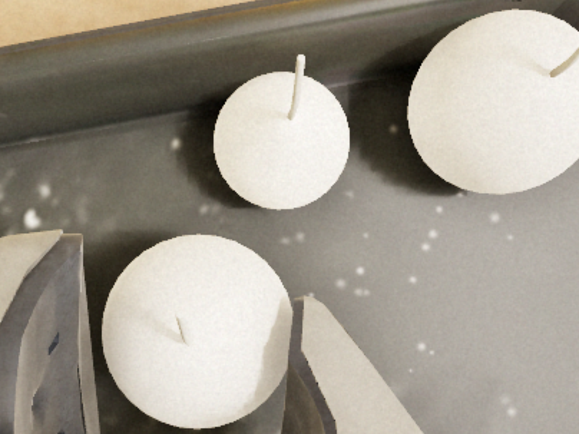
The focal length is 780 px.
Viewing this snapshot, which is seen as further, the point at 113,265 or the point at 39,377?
the point at 113,265

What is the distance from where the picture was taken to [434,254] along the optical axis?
0.518 feet

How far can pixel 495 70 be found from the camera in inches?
4.86

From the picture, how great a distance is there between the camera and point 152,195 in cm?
15.4

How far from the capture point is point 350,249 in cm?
15.7

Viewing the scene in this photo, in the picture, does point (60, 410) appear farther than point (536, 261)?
No

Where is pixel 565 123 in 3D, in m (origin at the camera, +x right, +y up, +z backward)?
(0.042, 0.014, -0.124)

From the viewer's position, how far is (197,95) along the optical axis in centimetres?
15.3

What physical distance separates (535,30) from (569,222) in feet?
0.163

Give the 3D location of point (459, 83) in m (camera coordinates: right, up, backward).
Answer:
(0.027, 0.021, -0.128)

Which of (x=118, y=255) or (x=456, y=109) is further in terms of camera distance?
(x=118, y=255)

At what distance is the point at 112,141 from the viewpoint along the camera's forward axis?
0.507ft

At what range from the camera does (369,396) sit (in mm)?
103

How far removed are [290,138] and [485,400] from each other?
7.1 cm

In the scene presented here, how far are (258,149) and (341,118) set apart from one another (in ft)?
0.058

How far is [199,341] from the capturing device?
10.7 cm
